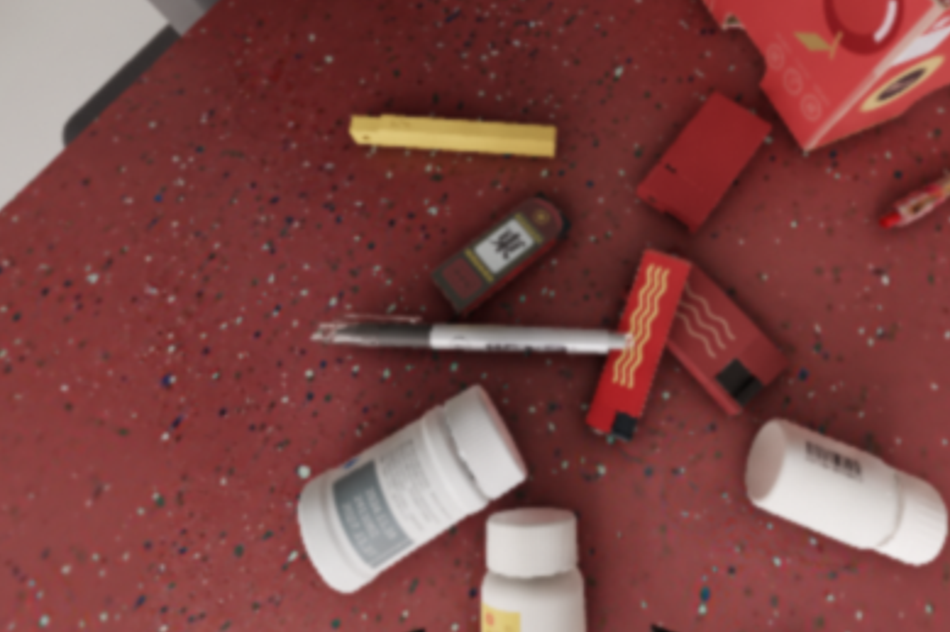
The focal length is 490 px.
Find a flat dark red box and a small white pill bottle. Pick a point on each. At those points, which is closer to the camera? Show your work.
Flat dark red box: pixel (702, 316), depth ≈ 21.4 cm
Small white pill bottle: pixel (838, 477), depth ≈ 17.2 cm
Compare the depths: 17.2 < 21.4
Closer to the camera: small white pill bottle
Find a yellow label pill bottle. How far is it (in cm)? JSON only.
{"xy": [533, 618], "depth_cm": 15.6}
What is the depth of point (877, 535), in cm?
16.9
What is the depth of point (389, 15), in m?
0.281
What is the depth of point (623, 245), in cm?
23.6
